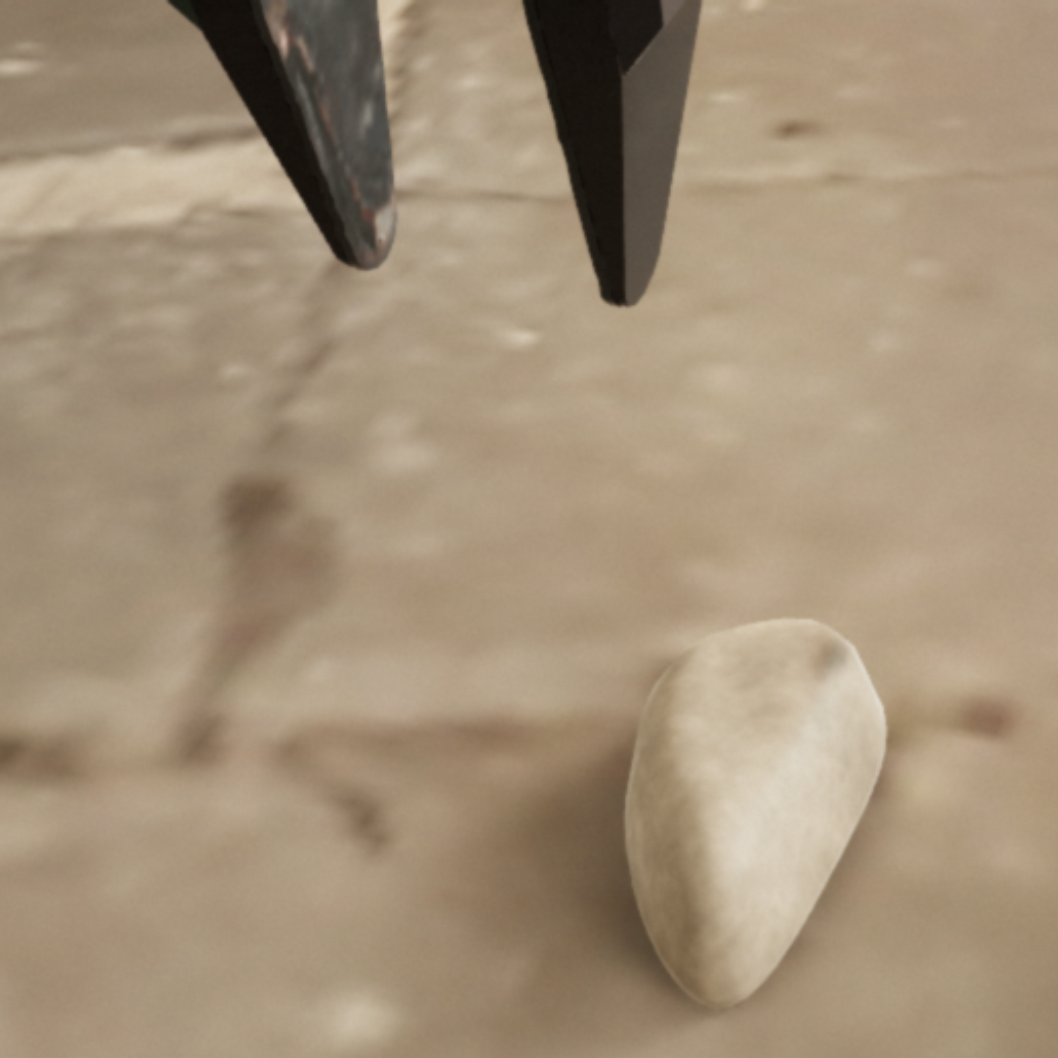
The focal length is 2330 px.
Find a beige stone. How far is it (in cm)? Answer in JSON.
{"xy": [708, 812], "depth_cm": 25.1}
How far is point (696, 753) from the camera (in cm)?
25.9
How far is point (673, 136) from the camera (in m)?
0.212
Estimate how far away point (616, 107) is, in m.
0.196
